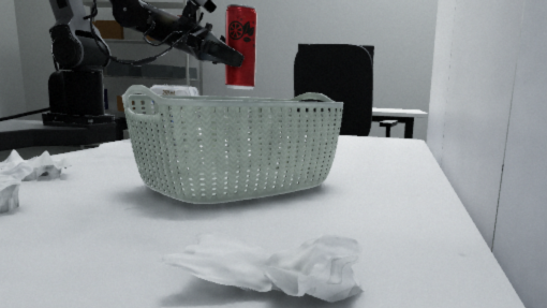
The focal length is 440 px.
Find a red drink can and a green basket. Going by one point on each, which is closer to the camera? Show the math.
Red drink can: pixel (246, 37), depth ≈ 80.2 cm
Green basket: pixel (312, 164), depth ≈ 45.9 cm
Depths: 45.9 < 80.2
Answer: green basket
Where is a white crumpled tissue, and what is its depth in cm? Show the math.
Pixel: (233, 264)
Edge pixels: (185, 247), (352, 271)
Size in pixels = √((352 − 185)² + (271 − 247)²) = 169 px
Actual size ≈ 9.2 cm
Depth = focal length × actual size / size in pixels = 440 × 9.2 / 169 = 24.0 cm
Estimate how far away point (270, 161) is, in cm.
41.6
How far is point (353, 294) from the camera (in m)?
0.236
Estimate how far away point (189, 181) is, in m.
0.382
